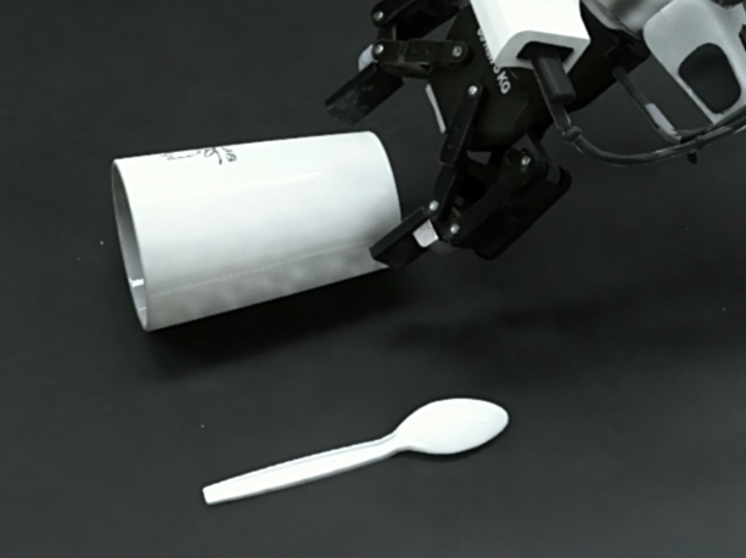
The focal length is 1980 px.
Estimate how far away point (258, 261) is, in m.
0.941
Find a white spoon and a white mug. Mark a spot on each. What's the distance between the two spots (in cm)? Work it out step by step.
White spoon: pixel (427, 434), depth ≈ 91.7 cm
White mug: pixel (172, 248), depth ≈ 92.2 cm
Offset in the image plane ≈ 14.7 cm
Depth offset = 92.2 - 91.7 = 0.5 cm
Distance = √(offset in the image plane² + depth offset²) = √(14.7² + 0.5²) = 14.7 cm
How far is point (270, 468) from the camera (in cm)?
91.1
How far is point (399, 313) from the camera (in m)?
0.985
